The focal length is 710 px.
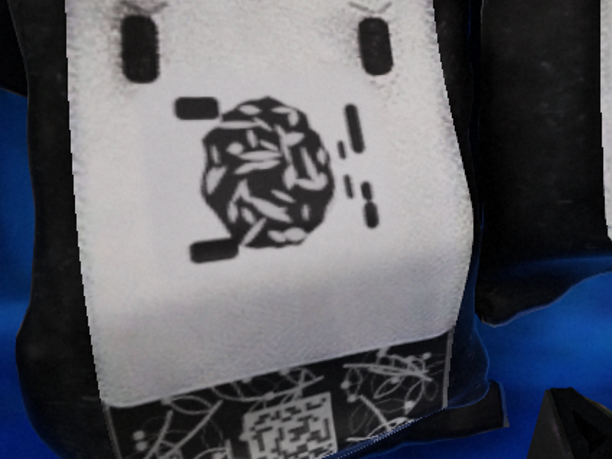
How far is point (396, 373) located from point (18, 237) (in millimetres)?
86

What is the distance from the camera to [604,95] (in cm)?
9.7

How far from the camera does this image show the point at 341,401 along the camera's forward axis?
114mm

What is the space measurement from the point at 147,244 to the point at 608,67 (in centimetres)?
6.6

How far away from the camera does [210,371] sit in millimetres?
104

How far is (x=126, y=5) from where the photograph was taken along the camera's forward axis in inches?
3.66

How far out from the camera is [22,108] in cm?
14.3

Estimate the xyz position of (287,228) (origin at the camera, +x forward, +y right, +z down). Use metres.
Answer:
(0.099, -0.002, 0.000)

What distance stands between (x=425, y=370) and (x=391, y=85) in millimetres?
47

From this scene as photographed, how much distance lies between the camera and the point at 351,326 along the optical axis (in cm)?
10.9

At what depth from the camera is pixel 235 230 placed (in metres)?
0.097

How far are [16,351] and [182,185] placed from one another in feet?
0.106

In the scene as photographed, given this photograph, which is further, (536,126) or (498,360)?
(498,360)

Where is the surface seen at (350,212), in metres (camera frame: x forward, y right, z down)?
(0.101, 0.006, -0.002)

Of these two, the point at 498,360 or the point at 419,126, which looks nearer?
the point at 419,126

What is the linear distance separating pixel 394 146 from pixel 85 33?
1.78 inches

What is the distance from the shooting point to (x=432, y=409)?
0.121 metres

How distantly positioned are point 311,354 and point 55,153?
0.047 m

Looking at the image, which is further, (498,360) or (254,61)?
(498,360)

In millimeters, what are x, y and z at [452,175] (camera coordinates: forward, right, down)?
(105, 22, -8)

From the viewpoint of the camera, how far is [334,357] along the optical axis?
11.1cm
